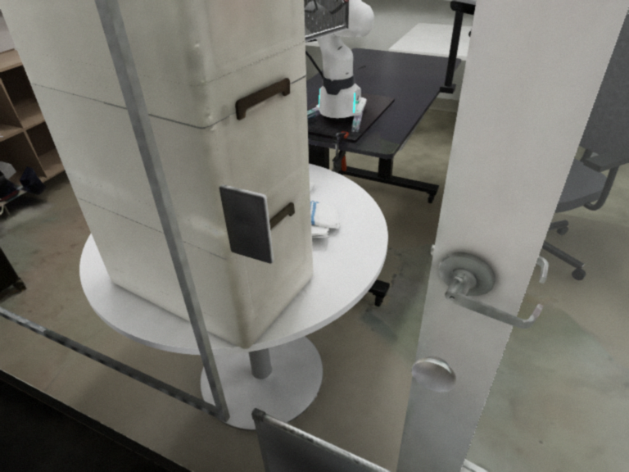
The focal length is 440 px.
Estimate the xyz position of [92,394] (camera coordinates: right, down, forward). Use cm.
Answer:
(-88.3, 63.2, 177.3)

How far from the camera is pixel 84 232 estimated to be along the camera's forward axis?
104.04 inches

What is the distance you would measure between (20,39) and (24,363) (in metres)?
1.58

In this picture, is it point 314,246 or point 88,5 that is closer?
point 88,5

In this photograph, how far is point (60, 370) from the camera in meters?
1.87

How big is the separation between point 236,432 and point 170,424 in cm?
25.4

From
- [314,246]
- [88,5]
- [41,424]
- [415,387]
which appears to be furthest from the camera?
[41,424]

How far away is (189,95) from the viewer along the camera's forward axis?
656 mm

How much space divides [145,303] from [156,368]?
0.86 metres

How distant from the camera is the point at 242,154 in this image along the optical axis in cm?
77.8

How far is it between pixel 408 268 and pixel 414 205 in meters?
0.59

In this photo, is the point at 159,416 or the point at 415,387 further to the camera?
the point at 159,416

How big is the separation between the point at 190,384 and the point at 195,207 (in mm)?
1219

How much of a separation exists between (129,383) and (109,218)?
1.07 meters

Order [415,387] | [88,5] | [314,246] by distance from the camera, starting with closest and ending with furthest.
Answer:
[88,5] → [415,387] → [314,246]

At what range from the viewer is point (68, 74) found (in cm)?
79.0

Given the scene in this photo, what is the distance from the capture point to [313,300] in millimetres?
1123

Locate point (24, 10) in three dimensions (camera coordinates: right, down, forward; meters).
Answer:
(-0.492, -0.384, 0.756)

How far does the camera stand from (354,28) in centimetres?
147.9

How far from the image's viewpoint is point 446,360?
972mm

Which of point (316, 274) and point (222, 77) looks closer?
point (222, 77)

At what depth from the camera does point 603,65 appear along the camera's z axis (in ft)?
1.75

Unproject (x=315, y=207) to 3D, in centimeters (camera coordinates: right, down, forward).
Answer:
(0.4, -8.8, 139.0)
